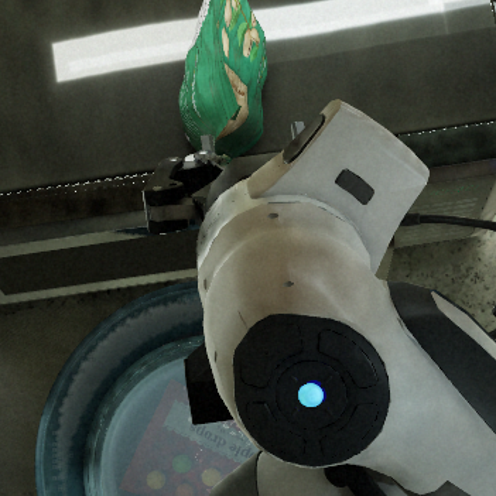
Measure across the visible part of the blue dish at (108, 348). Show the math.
True span ≈ 20.2 cm
Opposite edges: (35, 482), (183, 282)
Span in pixels = √((183 − 35)² + (482 − 282)²) = 249 px
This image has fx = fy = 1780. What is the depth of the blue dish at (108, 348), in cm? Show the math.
Depth = focal length × true span / span in pixels = 1780 × 20.2 / 249 = 144.4 cm
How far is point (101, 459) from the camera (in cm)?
150.2
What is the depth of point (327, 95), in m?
1.336
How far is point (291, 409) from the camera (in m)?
0.780
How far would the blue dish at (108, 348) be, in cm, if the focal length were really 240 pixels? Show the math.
Depth = focal length × true span / span in pixels = 240 × 20.2 / 249 = 19.5 cm
